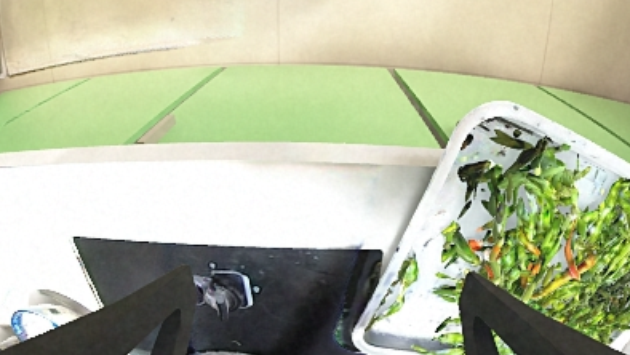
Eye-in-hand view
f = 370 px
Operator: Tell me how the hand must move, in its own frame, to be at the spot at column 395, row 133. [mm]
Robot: Measured from the fingertips in the end effector's frame, the spot at column 395, row 133 lies 92 mm right, 89 mm down and 406 mm forward.
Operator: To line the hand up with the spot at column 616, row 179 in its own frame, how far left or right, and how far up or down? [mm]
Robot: The sideways and vertical offset from the gripper's axis to the spot at column 616, row 179 is 278 mm right and 38 mm down.
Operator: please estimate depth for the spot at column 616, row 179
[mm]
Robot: Looking through the camera, the spot at column 616, row 179 is about 277 mm away.
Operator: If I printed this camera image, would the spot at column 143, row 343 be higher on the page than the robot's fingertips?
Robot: No.
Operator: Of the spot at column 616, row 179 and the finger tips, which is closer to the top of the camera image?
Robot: The spot at column 616, row 179 is closer to the top edge than the finger tips.
